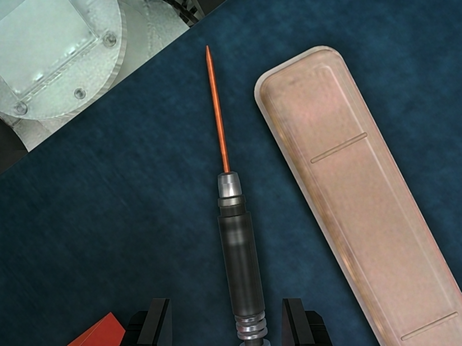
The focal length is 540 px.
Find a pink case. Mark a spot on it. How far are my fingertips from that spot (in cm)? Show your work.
Where the fingertips would meet: at (226, 326), depth ~ 20.9 cm
Pink case: at (381, 210), depth ~ 26.0 cm
Ahead = object depth - fingertip depth = 26.0 - 20.9 = 5.1 cm
Right of the fingertips ~ 7.4 cm
Down from the fingertips ~ -4.2 cm
Total distance = sqrt(ahead**2 + right**2 + down**2) = sqrt(5.1**2 + 7.4**2 + (-4.2)**2) = 9.9 cm
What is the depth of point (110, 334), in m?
0.279
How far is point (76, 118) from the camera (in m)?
0.295
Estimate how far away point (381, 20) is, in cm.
27.9
